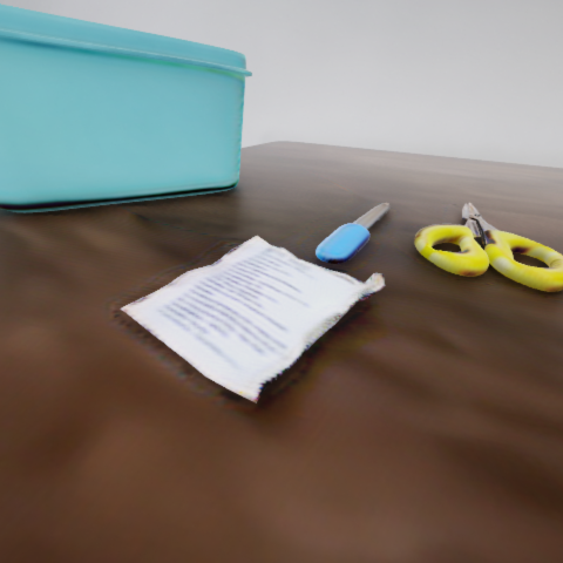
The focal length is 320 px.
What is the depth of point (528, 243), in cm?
12.7
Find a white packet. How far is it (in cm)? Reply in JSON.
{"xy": [208, 323], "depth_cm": 6.6}
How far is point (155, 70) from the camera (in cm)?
13.2
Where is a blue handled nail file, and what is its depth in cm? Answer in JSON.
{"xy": [338, 250], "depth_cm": 11.2}
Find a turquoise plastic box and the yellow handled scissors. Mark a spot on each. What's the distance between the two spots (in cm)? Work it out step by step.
Turquoise plastic box: pixel (73, 115), depth ≈ 12.2 cm
Yellow handled scissors: pixel (470, 263), depth ≈ 10.5 cm
Difference in the image plane ≈ 15.4 cm
Depth difference = 12.2 − 10.5 = 1.7 cm
Distance = √(difference in the image plane² + depth difference²) = √(15.4² + 1.7²) = 15.5 cm
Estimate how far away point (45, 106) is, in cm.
11.6
